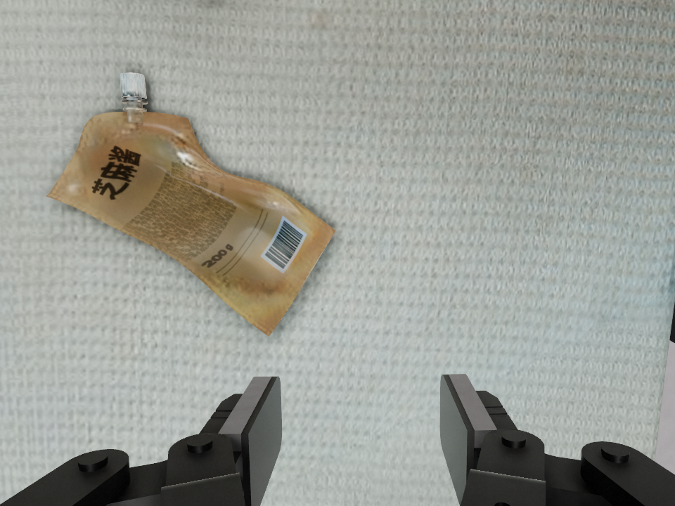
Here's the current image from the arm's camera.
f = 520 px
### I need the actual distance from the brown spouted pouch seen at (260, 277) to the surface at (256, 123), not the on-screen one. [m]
About 0.109m.

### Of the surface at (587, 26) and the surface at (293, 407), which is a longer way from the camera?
The surface at (293, 407).

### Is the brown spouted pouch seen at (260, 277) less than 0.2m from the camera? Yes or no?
No.

